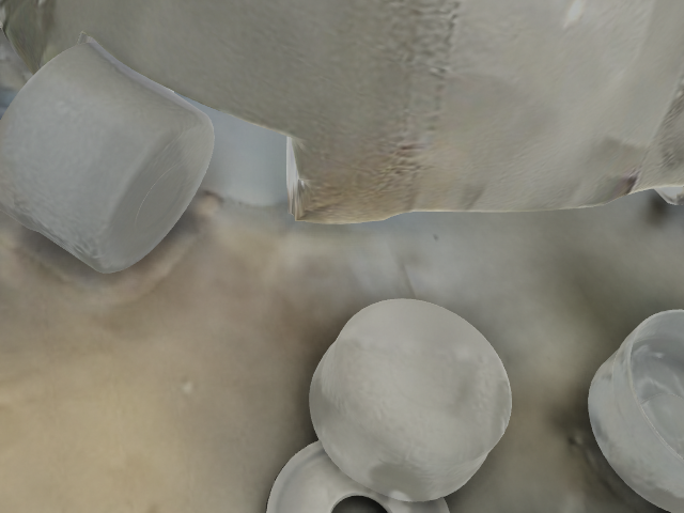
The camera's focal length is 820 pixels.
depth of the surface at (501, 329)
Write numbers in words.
Two hundred eighty millimetres
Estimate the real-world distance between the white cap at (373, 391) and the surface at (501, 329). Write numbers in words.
Seventy-seven millimetres
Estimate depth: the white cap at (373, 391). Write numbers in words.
Two hundred twenty millimetres
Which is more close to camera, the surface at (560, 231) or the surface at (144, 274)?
The surface at (144, 274)
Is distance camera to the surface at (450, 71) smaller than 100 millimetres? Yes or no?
No
